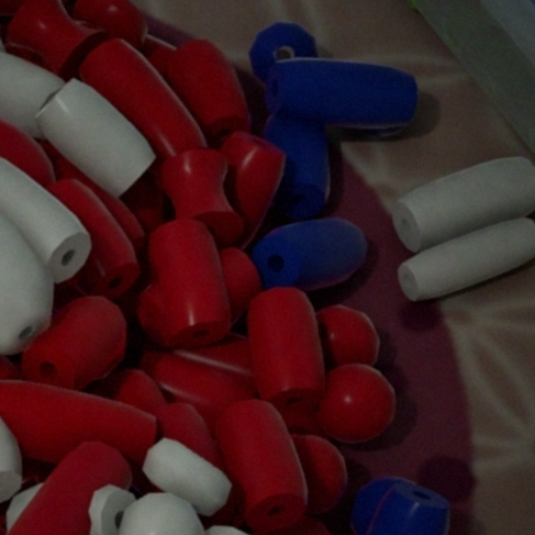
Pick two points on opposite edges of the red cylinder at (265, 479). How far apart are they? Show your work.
Physical span ≈ 2.6 cm
Edge pixels: (240, 401), (282, 529)
Span in pixels = √((282 − 240)² + (529 − 401)²) = 135 px
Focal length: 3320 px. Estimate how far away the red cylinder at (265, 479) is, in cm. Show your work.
Depth = focal length × physical span ÷ span in pixels = 3320 × 2.6 ÷ 135 = 63.9 cm
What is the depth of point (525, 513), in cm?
67.8
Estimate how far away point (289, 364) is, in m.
0.667
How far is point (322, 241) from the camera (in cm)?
69.3
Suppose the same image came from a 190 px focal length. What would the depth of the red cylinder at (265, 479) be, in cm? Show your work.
Depth = focal length × physical span ÷ span in pixels = 190 × 2.6 ÷ 135 = 3.7 cm
